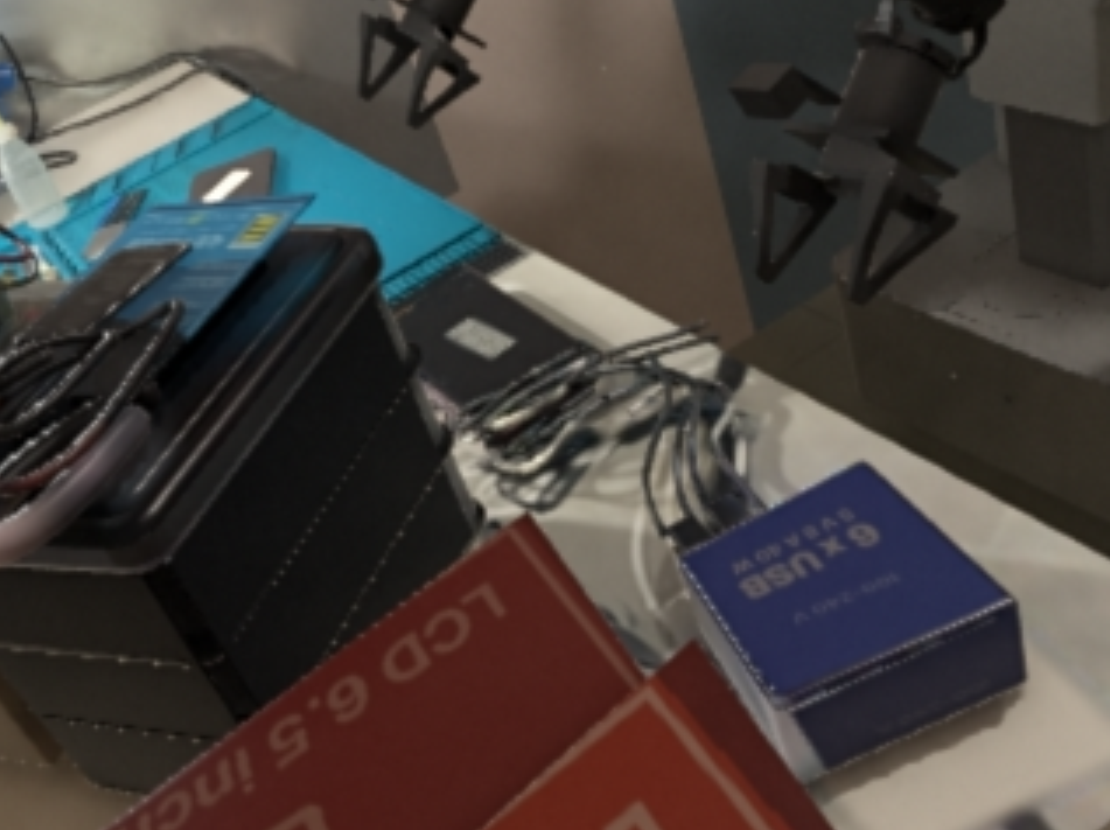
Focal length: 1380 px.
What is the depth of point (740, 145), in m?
1.870
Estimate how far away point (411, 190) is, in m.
1.019
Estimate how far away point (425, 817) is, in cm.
42.9
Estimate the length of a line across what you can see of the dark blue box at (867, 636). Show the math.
True size ≈ 11.1 cm
Endpoints: (801, 487), (912, 735)
Size in the image = sqrt((912 - 801)^2 + (735 - 487)^2) = 272 px
